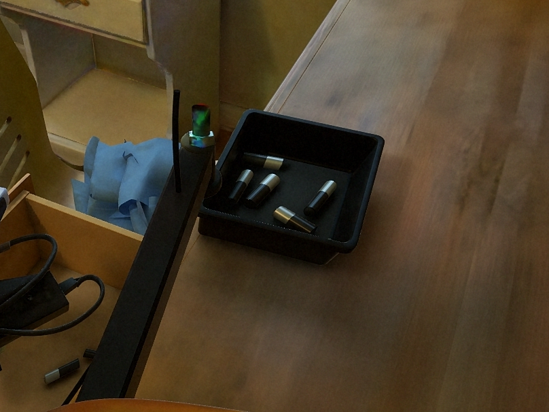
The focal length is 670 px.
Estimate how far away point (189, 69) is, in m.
1.656
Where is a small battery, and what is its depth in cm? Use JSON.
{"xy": [65, 368], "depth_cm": 77.0}
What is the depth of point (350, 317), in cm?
64.2
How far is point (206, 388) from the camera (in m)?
0.588
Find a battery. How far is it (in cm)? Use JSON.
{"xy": [286, 217], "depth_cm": 71.6}
